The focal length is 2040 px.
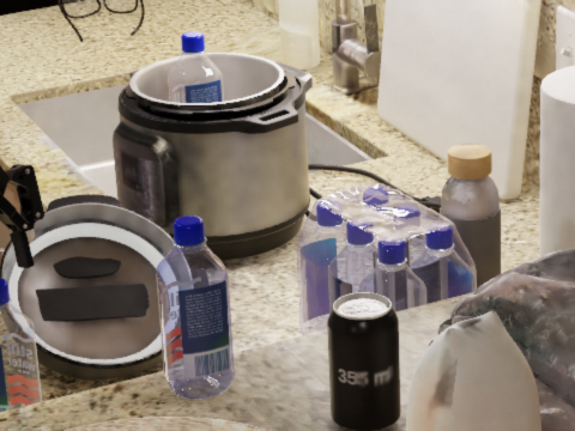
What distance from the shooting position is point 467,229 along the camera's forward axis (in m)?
2.270

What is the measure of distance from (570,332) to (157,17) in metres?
1.693

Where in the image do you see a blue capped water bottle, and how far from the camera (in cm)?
(188,314), 194.8 cm

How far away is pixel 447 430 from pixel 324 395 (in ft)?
0.786

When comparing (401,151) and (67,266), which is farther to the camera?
(401,151)

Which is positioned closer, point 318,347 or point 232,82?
point 318,347

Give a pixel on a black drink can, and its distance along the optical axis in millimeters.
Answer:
[367,344], 1874 millimeters

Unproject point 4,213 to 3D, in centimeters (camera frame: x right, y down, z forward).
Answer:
(-29.3, -0.2, 211.1)

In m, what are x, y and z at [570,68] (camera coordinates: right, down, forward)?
(0.324, -0.168, 2.339)

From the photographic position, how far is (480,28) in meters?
2.710

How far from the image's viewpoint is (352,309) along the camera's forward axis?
6.224ft

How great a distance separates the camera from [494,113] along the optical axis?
2701mm

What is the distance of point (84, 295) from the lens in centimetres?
237.8

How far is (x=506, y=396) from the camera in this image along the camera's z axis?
5.820 feet

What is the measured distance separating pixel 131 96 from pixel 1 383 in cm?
54.8

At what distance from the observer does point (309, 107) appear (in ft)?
10.181

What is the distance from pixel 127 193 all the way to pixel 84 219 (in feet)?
0.496

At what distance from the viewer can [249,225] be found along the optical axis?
2542 millimetres

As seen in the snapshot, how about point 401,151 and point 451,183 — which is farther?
point 401,151
